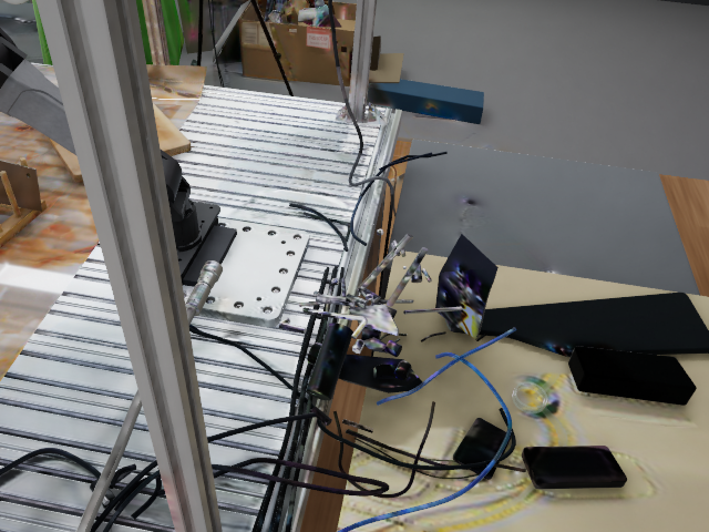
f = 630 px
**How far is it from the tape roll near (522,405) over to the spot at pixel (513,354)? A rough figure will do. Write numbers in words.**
eleven centimetres

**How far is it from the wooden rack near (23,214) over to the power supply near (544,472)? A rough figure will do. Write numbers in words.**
ninety-two centimetres

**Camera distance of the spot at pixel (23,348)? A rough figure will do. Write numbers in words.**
eighty-nine centimetres

